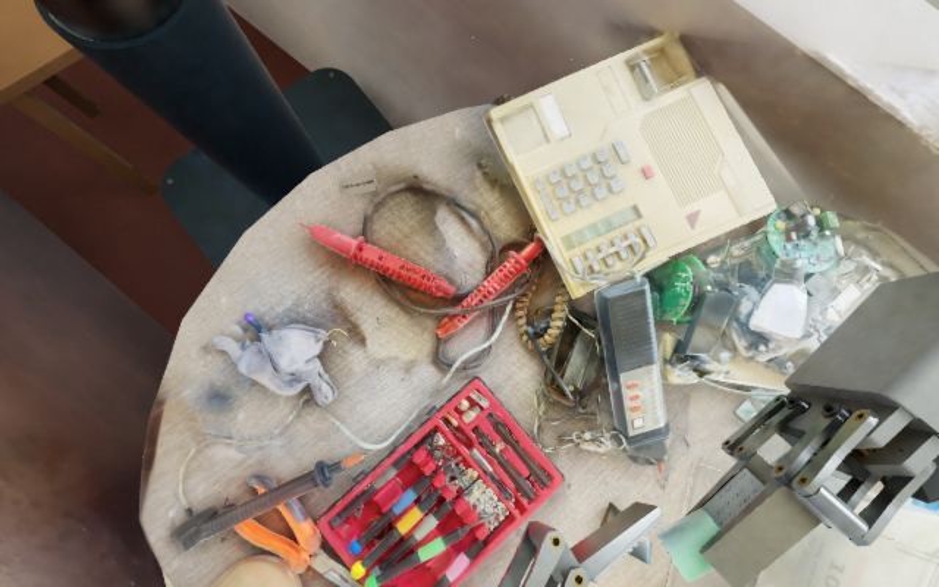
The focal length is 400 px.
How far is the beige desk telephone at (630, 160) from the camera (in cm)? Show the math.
Physical size ≈ 22.0 cm
Edge pixels: (525, 206), (729, 118)
Apparent size = √((729 - 525)² + (206 - 118)²) = 222 px
Distance = focal length × physical size / apparent size = 400 × 22.0 / 222 = 39.6 cm
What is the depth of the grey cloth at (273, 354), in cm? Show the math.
Physical size ≈ 12.1 cm
Edge pixels: (212, 338), (322, 367)
Apparent size = √((322 - 212)² + (367 - 338)²) = 114 px
Distance = focal length × physical size / apparent size = 400 × 12.1 / 114 = 42.5 cm
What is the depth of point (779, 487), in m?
0.212
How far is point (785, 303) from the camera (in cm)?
35.9
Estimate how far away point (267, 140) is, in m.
0.602
